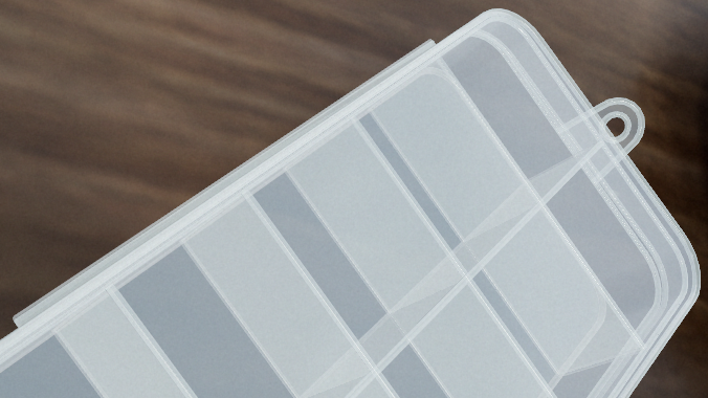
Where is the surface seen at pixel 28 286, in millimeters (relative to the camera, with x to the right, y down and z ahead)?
(-45, 12, 130)

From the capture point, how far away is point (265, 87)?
0.169m

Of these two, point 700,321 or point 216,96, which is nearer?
point 216,96

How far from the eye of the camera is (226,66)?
0.543 feet

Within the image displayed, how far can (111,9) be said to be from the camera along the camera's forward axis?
156 millimetres

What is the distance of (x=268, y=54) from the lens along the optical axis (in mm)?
172

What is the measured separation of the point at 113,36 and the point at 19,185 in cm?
3.2

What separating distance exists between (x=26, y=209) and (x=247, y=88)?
0.047 m

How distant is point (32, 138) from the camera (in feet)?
0.455

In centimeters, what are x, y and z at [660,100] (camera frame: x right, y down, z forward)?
(7.6, -2.5, 24.3)

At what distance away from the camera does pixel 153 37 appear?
0.159m

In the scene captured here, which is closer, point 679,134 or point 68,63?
point 68,63

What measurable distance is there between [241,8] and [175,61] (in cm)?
2.0

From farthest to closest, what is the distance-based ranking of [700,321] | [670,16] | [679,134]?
[670,16] > [679,134] > [700,321]

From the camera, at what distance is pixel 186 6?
0.542 feet

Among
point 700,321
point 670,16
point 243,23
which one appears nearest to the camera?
point 243,23

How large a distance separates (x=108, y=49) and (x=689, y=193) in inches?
5.79

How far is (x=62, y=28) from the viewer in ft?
0.489

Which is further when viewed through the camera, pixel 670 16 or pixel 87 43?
pixel 670 16

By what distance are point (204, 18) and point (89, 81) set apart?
0.027 m

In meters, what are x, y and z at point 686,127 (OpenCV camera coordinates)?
(0.083, -0.018, 0.245)

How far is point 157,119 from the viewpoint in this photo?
15.3 centimetres

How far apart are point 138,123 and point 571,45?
0.118m
